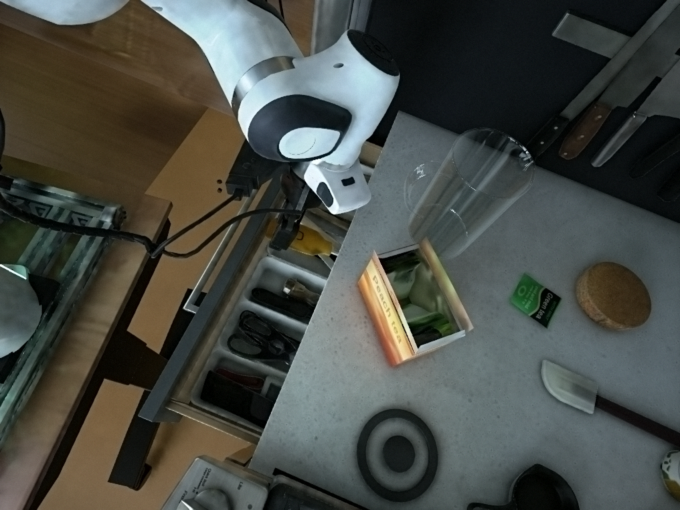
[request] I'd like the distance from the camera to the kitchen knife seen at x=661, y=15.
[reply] ~48.7 centimetres
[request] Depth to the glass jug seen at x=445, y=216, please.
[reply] ~54.6 centimetres
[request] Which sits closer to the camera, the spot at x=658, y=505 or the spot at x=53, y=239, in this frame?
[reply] the spot at x=658, y=505
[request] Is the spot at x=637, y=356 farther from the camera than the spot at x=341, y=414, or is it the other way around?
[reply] the spot at x=637, y=356
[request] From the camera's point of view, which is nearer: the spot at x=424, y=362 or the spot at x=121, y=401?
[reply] the spot at x=424, y=362
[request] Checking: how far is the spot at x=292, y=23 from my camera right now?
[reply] ~216.7 centimetres
